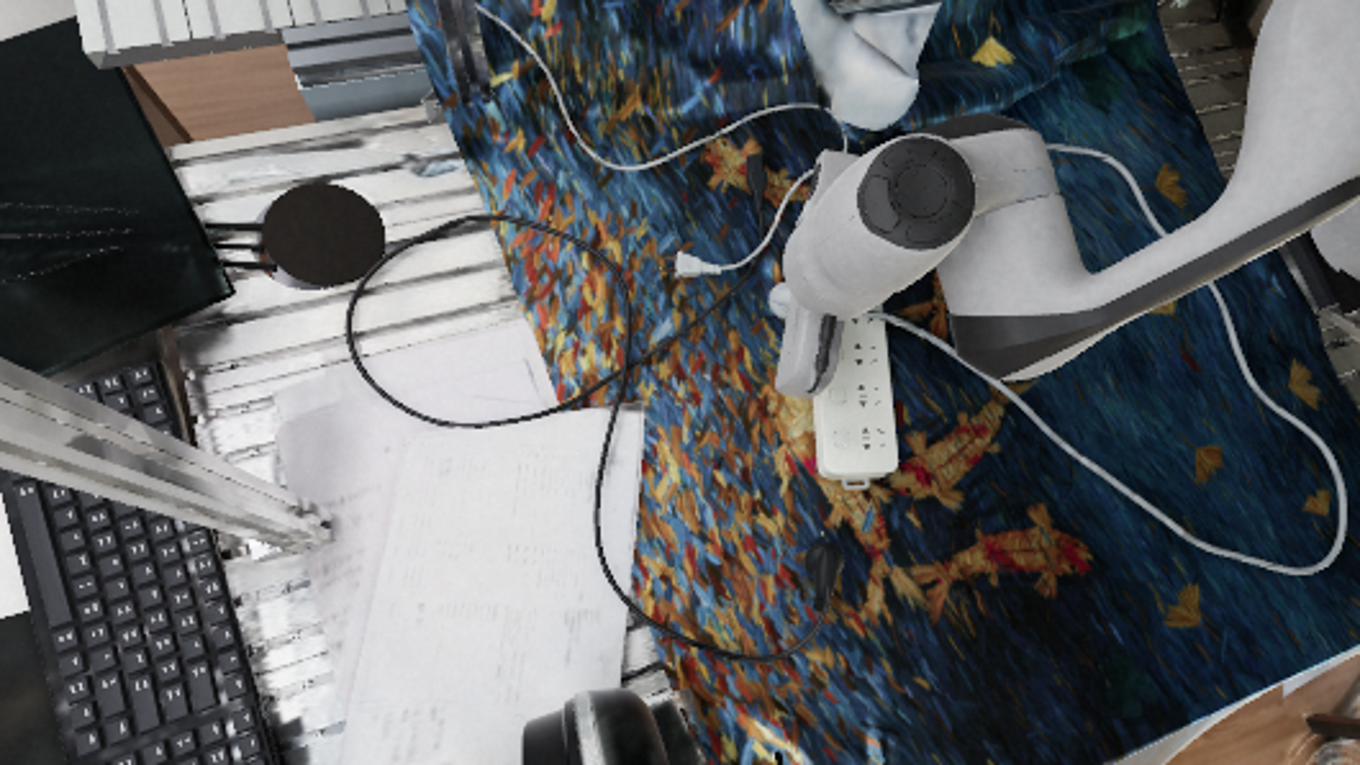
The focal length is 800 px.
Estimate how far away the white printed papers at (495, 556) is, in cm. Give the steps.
True size: about 22.5 cm
Endpoints: (313, 586), (594, 540)
Size in pixels = sqrt((594 - 313)^2 + (586 - 540)^2) = 285 px
Depth = focal length * true size / size in pixels = 800 * 22.5 / 285 = 63.2 cm
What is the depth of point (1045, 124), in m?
0.93
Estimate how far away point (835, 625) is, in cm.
73.1
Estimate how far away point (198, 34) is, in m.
0.68
